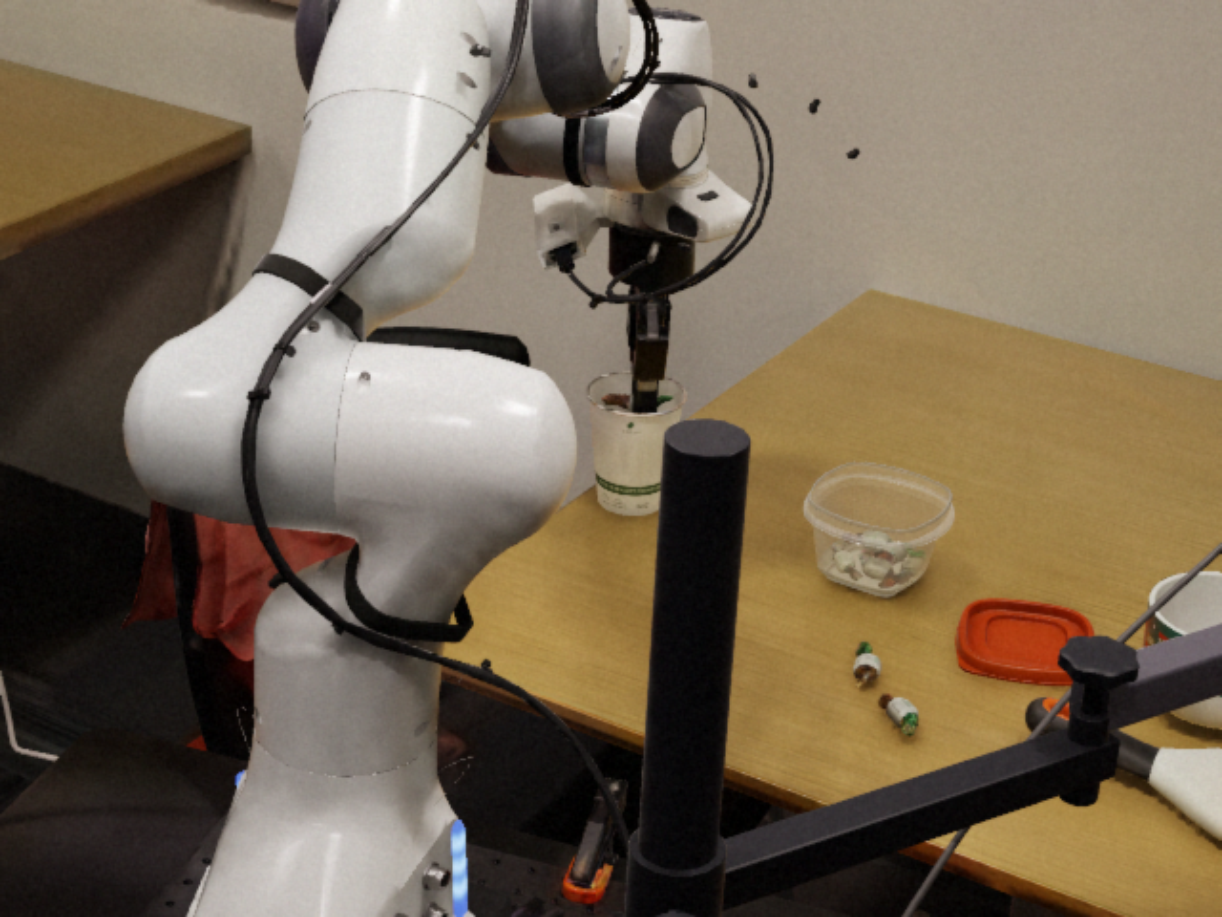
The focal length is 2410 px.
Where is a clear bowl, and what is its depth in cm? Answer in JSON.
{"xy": [886, 509], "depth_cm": 210.6}
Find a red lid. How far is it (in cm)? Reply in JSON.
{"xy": [1012, 637], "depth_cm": 198.6}
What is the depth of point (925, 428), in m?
2.342
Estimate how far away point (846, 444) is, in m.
2.305
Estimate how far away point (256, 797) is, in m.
1.434
